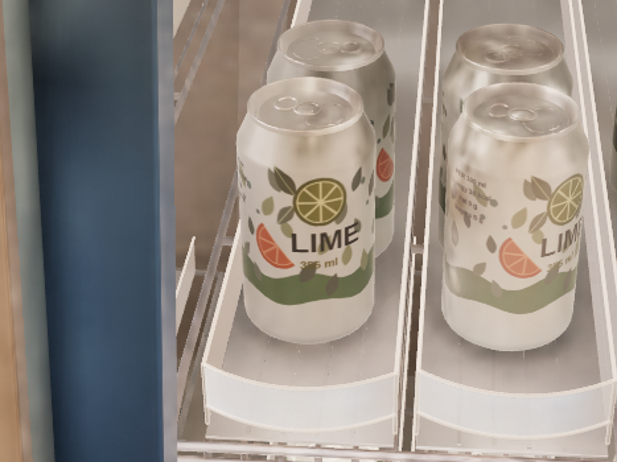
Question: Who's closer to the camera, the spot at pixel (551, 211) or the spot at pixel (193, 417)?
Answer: The spot at pixel (551, 211).

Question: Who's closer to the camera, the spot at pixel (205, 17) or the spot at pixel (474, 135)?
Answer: The spot at pixel (474, 135).

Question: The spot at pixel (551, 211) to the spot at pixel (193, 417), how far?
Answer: 64 cm.

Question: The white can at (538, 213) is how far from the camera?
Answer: 65 cm.

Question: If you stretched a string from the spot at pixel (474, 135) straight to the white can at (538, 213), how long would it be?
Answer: 5 cm.

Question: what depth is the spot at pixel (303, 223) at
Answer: 66 cm.

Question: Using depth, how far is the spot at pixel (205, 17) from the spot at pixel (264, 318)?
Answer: 53 cm.

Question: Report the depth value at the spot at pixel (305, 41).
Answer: 73 cm.

